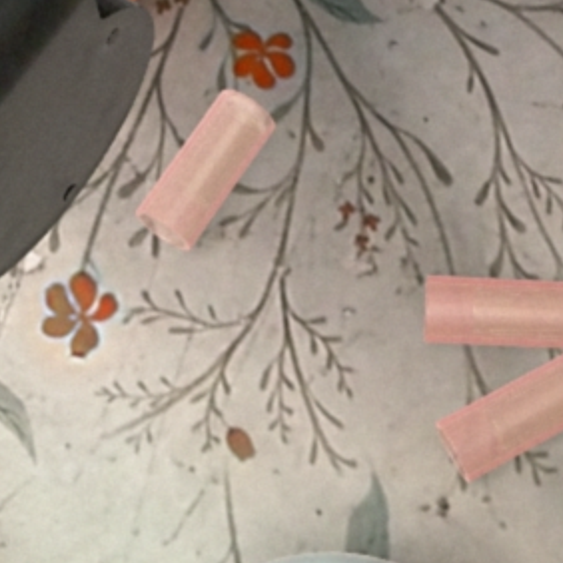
The picture puts the pink pen cap seen at [168, 200] at a depth of 62.9 cm.
The pink pen cap seen at [168, 200] lies at a distance from point [508, 382] of about 8.6 cm.
The direct distance between point [494, 38] and point [274, 102] works out to 5.3 cm.
As far as I can tell, point [508, 382] is 62.7 cm from the camera.
Looking through the camera, point [164, 414] is about 63.0 cm away.
From point [498, 72] to point [184, 340] it is 9.5 cm.
Seen from the camera, point [498, 72] lies at a depth of 65.1 cm.
